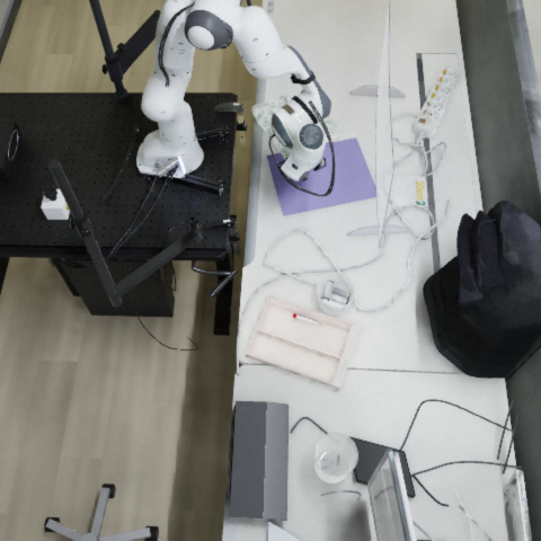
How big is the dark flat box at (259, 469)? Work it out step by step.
Real span ≈ 30.5 cm
Opposite edges: (257, 519), (263, 401)
Span in pixels = sqrt((263 - 257)^2 + (519 - 401)^2) = 118 px
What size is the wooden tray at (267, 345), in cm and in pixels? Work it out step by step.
Real span ≈ 28.8 cm
Opposite edges: (257, 326), (350, 357)
Span in pixels = sqrt((350 - 257)^2 + (357 - 326)^2) = 98 px
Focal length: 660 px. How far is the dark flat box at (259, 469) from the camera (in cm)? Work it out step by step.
Depth = focal length * real span / span in pixels = 660 * 30.5 / 118 = 170.6 cm
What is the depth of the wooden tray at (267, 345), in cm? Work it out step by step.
Depth = focal length * real span / span in pixels = 660 * 28.8 / 98 = 194.0 cm
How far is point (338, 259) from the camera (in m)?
2.079
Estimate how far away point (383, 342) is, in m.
1.936
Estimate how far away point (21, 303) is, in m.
2.895
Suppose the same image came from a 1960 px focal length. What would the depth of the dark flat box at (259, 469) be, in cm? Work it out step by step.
Depth = focal length * real span / span in pixels = 1960 * 30.5 / 118 = 506.6 cm
